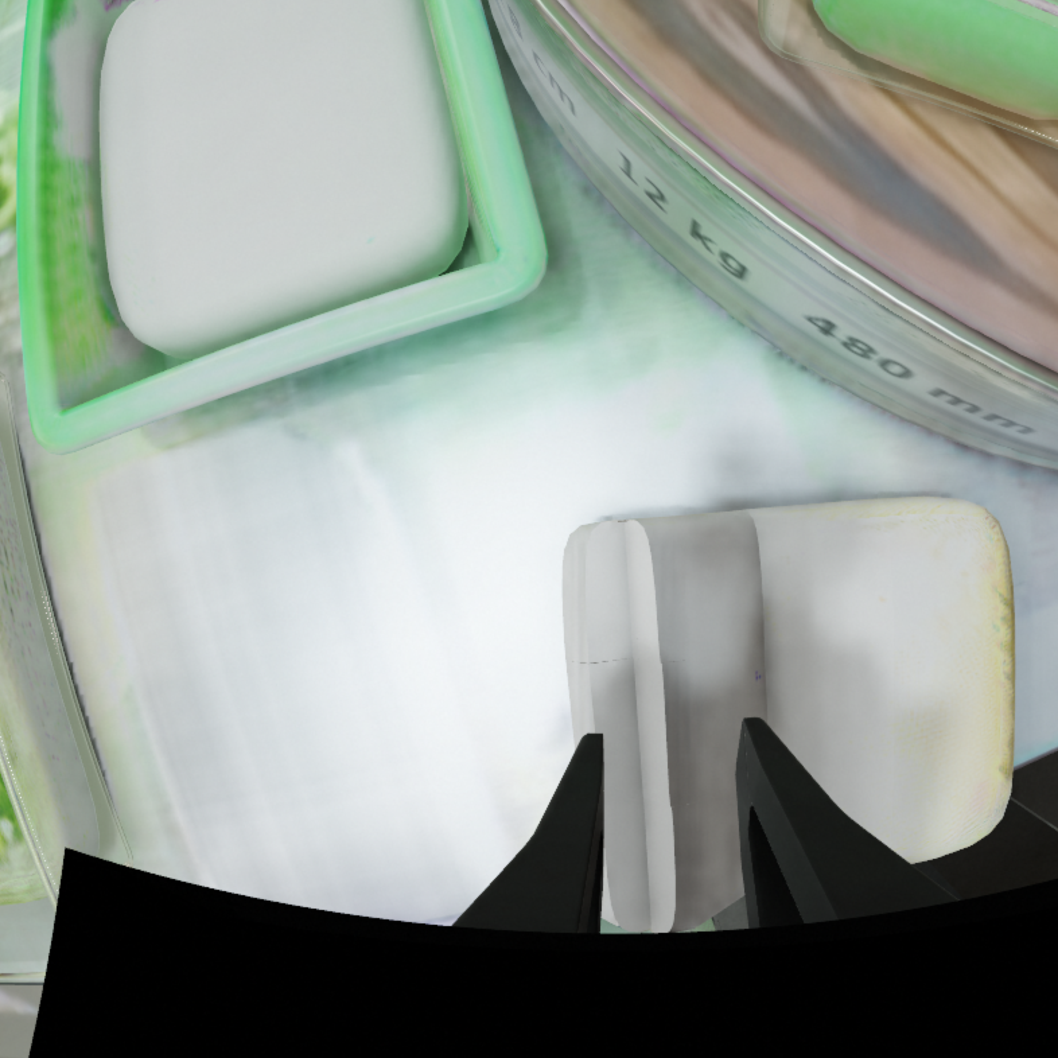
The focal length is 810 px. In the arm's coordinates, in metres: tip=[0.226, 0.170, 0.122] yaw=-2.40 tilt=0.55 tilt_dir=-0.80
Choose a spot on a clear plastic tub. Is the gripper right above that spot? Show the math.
Clear plastic tub: pixel (831, 3)
Going straight down, the gripper lands at: (658, 685)
Error right in the picture ≈ 0.033 m
Error up in the picture ≈ 0.139 m
Picture right, in the arm's axes = (cos(yaw), sin(yaw)) = (cos(-2.40), sin(-2.40)) = (-0.737, -0.675)
Picture up, in the arm's axes = (-sin(yaw), cos(yaw)) = (0.675, -0.737)
Move = error right × picture right + error up × picture up = 0.033 × (-0.737, -0.675) + 0.139 × (0.675, -0.737) = (0.070, -0.125) m
New position = tip + move = (0.226, 0.170) + (0.070, -0.125) = (0.296, 0.045) m
Length of the move = √(0.070² + (-0.125)²) = 0.143 m
Lined up (within 0.02 m)? 0.143 ≥ 0.02, so no
